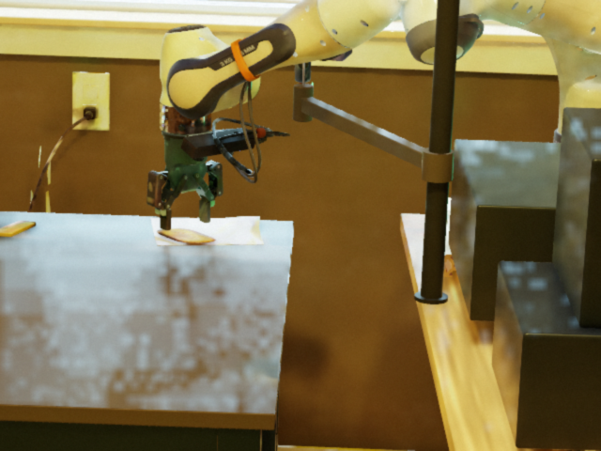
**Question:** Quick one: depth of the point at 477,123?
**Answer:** I'd say 4.68 m.

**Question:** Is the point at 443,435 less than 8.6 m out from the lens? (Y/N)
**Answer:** Y

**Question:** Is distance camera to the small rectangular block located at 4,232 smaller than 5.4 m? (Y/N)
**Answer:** Y

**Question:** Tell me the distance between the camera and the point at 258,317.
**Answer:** Roughly 3.64 m from the viewpoint.

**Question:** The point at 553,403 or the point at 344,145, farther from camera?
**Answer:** It's the point at 344,145.

